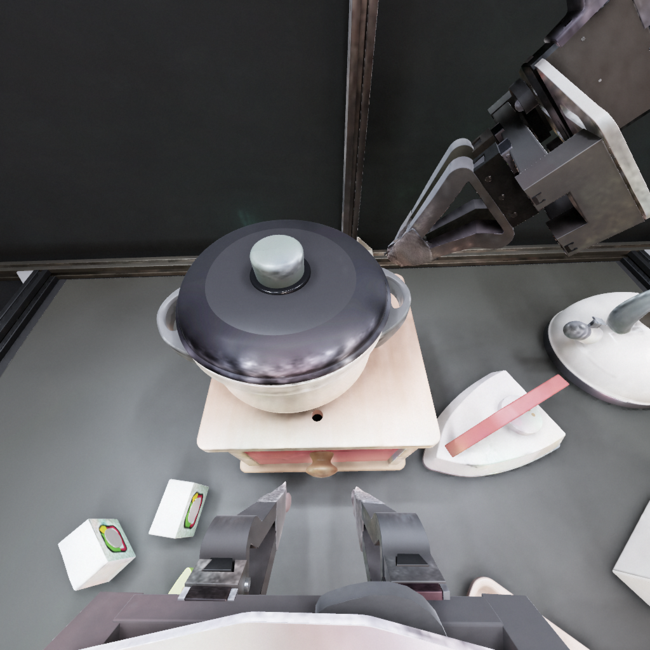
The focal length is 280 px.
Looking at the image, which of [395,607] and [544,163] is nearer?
[395,607]

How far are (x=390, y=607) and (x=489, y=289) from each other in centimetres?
39.6

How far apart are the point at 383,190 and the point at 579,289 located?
30.9 centimetres

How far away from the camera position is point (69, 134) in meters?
0.279

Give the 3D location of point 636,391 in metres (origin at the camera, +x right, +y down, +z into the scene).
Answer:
(0.303, 0.064, 0.269)

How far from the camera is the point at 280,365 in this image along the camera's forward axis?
121 mm

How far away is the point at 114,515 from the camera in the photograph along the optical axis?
240 mm

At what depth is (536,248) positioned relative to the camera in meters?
0.413

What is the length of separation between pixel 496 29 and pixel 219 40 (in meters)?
0.230

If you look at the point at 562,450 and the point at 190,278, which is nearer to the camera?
the point at 190,278

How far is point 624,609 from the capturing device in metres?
0.204

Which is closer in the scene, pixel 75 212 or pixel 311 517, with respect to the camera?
pixel 311 517

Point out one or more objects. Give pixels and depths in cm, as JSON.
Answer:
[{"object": "white box", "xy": [102, 553], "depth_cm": 19.8}, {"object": "dark pot lid", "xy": [318, 298], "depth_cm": 13.9}]

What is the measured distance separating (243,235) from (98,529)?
246 mm

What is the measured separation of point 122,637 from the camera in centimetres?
8.4

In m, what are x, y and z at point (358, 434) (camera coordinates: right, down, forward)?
(0.021, 0.068, 0.171)

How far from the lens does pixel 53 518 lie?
239 millimetres

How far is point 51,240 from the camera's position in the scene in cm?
38.0
